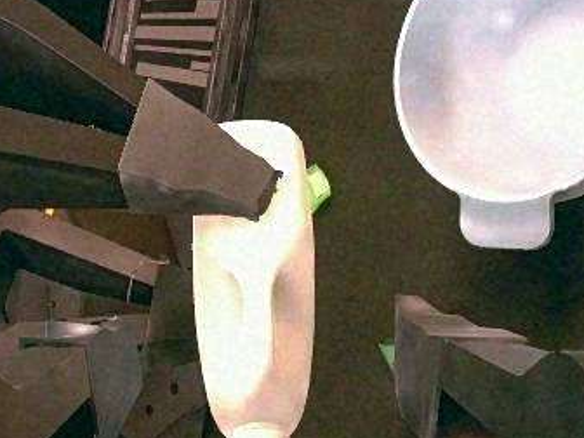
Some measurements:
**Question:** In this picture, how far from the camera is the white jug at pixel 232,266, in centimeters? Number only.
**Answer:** 13.6

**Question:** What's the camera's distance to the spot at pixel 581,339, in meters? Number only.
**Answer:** 0.313

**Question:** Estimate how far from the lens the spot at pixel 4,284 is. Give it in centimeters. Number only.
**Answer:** 20.0

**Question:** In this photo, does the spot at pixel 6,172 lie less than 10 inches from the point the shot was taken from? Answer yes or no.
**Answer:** yes

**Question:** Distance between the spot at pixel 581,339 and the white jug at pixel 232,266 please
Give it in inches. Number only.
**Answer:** 8.9

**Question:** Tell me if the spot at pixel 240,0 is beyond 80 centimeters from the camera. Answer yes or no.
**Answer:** no

